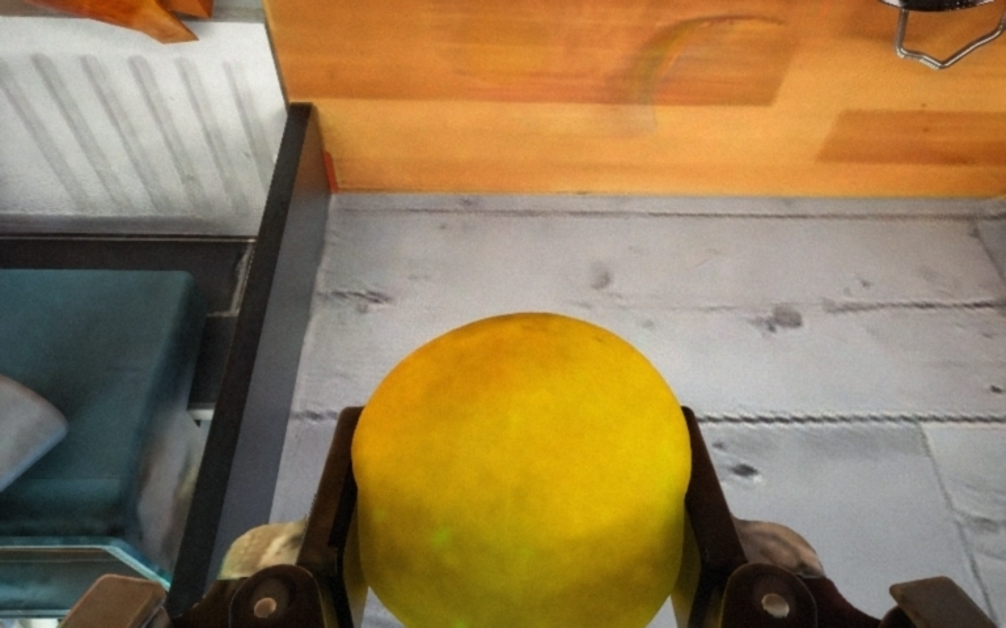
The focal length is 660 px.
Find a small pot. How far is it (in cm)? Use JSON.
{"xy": [905, 4], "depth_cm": 21.5}
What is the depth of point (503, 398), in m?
0.099
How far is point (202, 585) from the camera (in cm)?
16.9
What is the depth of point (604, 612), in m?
0.099
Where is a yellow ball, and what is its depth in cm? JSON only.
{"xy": [507, 428], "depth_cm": 9.7}
